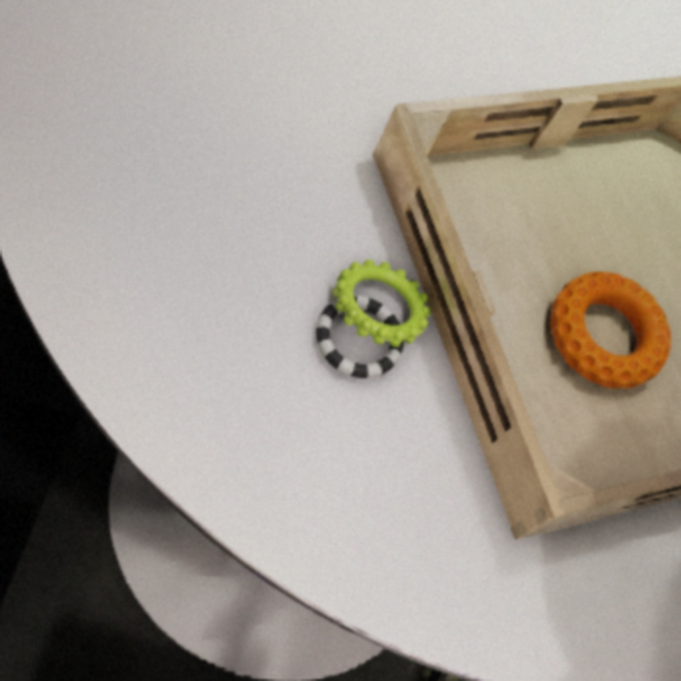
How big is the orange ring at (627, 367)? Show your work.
Actual size ≈ 8.6 cm
Opposite edges: (551, 329), (669, 329)
Size in pixels = 669 - 551 = 118 px
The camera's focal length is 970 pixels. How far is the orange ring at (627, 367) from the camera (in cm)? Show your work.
Depth = focal length · actual size / size in pixels = 970 · 8.6 / 118 = 70.7 cm
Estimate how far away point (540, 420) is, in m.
0.658
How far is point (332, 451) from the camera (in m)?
0.620
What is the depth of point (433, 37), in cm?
76.3
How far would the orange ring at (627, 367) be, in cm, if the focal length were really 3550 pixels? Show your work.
Depth = focal length · actual size / size in pixels = 3550 · 8.6 / 118 = 258.7 cm
